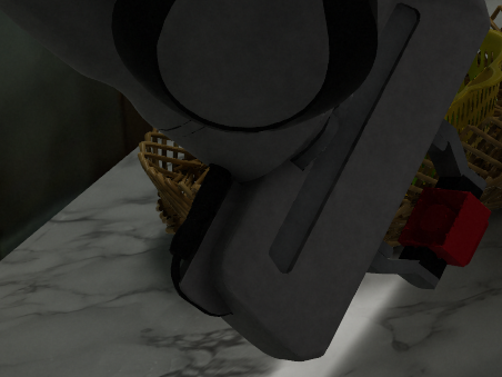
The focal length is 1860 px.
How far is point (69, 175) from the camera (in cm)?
169.3
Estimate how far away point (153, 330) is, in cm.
111.1
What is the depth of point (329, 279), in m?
0.868
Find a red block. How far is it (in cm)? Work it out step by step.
Pixel: (447, 225)
Edges: (413, 208), (480, 241)
Apparent span = sqrt((480 - 413)^2 + (241 - 208)^2) = 75 px
Physical span: about 3.7 cm
Distance from the camera = focal length * physical span / apparent span = 1860 * 3.7 / 75 = 91.8 cm
